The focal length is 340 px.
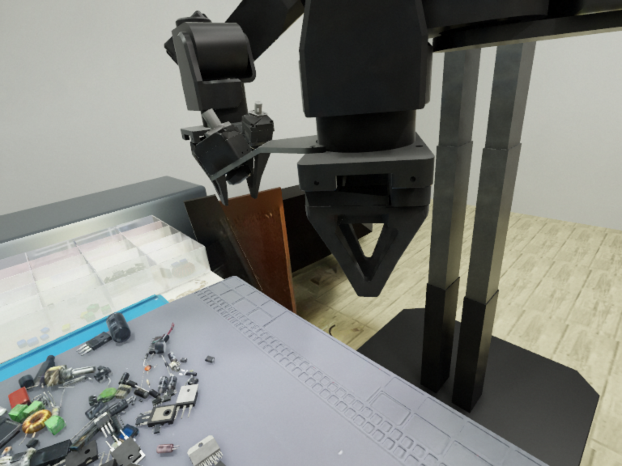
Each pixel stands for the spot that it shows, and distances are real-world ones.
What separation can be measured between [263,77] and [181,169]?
0.692m

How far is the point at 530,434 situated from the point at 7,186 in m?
1.794

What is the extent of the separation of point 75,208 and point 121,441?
82.1 cm

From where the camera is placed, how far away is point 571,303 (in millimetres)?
1637

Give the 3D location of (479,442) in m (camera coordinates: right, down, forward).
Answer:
(0.123, 0.153, 0.245)

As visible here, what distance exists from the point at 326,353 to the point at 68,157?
1.420m

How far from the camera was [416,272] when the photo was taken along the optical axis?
6.628 feet

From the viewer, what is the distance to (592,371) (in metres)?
1.271

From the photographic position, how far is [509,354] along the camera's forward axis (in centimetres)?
106.5

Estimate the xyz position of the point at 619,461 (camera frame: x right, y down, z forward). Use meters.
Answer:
(0.902, 0.670, 0.981)

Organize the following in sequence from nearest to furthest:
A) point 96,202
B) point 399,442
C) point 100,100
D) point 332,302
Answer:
point 399,442 < point 96,202 < point 100,100 < point 332,302

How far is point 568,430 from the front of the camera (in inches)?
32.67

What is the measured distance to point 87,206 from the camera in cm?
89.7

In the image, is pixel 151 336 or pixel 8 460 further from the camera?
pixel 151 336

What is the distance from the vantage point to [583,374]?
1261mm

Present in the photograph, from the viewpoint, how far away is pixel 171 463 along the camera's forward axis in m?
0.248

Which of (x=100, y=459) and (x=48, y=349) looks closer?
(x=100, y=459)
